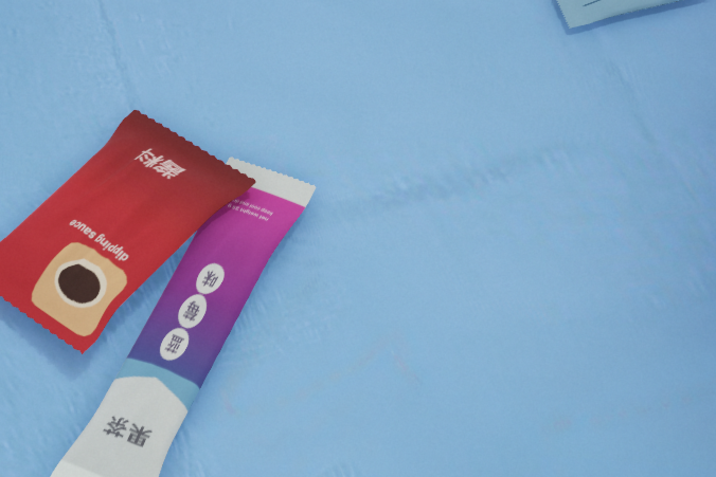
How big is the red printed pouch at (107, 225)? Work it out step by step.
True size ≈ 9.9 cm
Opposite edges: (21, 311), (192, 142)
Size in the image = √((192 - 21)² + (311 - 142)²) = 240 px
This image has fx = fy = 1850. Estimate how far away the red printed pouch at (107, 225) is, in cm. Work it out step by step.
Distance = focal length × true size / size in the image = 1850 × 9.9 / 240 = 76.3 cm
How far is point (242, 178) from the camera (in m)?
0.72
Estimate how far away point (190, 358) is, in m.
0.68
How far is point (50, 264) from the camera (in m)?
0.70
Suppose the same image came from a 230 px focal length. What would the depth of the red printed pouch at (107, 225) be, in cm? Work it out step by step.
Distance = focal length × true size / size in the image = 230 × 9.9 / 240 = 9.5 cm
